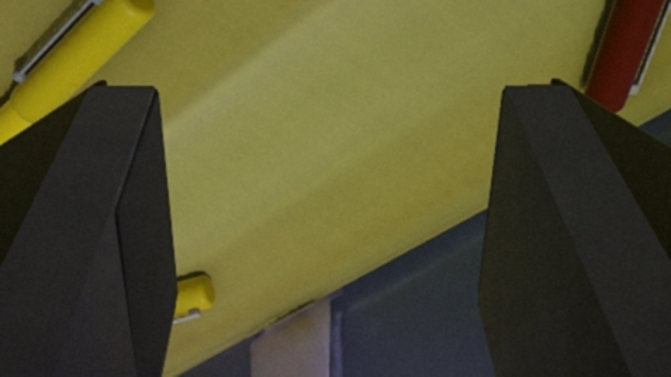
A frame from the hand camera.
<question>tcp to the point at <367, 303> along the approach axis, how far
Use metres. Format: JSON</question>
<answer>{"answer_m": 0.234}</answer>
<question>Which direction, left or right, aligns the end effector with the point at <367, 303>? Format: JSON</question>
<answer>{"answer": "right"}</answer>
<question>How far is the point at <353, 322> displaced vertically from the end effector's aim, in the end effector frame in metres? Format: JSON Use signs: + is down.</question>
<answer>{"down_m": 0.231}</answer>
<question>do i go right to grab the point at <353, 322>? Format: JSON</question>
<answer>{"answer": true}</answer>
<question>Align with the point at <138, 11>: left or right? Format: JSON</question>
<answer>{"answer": "left"}</answer>
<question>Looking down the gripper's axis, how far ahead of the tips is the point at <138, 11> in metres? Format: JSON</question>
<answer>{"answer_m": 0.160}</answer>
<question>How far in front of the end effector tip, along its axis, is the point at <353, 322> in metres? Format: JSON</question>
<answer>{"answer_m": 0.230}</answer>
